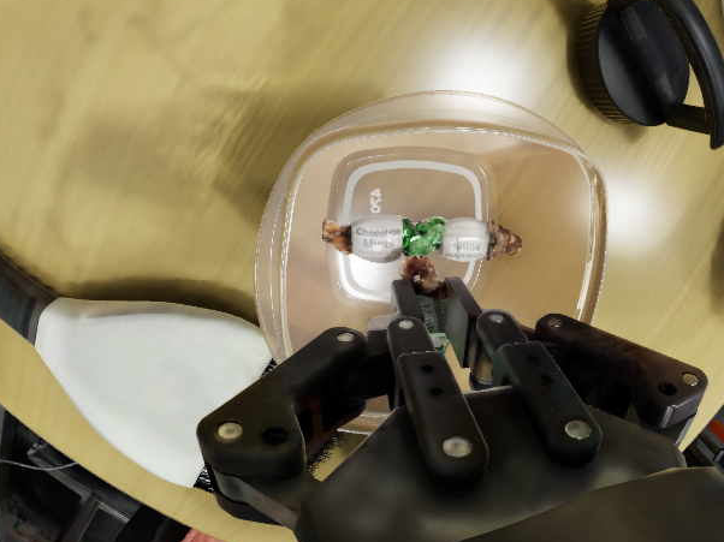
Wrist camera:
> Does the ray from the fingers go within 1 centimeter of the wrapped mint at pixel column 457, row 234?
nope
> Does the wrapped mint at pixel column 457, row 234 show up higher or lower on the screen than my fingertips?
higher
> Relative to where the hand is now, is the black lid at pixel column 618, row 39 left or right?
right
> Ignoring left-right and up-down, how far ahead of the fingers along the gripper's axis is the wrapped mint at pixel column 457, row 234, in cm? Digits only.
1.7
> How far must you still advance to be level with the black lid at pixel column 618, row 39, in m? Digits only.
0.015
